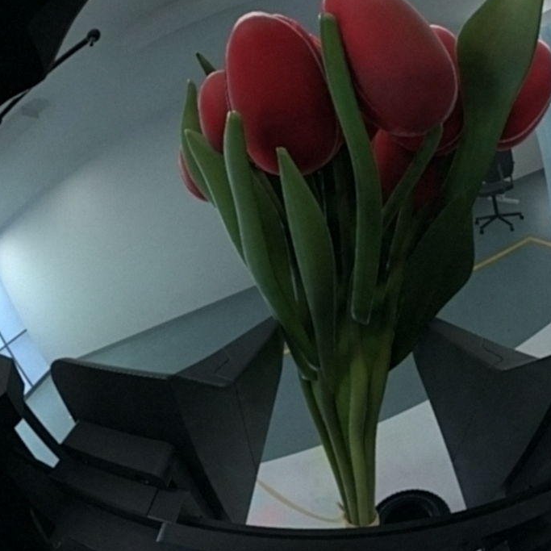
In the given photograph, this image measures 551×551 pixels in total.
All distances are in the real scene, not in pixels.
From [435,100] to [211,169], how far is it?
0.076 metres

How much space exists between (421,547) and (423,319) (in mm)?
76

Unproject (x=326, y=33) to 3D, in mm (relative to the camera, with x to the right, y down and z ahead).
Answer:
(10, -53, 51)

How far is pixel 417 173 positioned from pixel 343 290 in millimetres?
47

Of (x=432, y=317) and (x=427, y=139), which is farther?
(x=432, y=317)

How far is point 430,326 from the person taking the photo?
3.30 inches

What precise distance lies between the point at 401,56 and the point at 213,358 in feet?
0.262

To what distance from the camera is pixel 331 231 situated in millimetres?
110

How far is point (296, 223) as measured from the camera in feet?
0.220

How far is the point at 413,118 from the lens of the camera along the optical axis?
52mm

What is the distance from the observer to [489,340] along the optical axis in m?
0.066

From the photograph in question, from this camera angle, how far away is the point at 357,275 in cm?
8.0

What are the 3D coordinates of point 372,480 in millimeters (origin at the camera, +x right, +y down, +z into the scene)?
(35, 81, 95)

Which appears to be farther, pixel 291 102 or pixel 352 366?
pixel 352 366

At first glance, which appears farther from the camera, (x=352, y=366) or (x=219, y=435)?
(x=352, y=366)

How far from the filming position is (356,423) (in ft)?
0.285

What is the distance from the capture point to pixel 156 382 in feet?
0.128
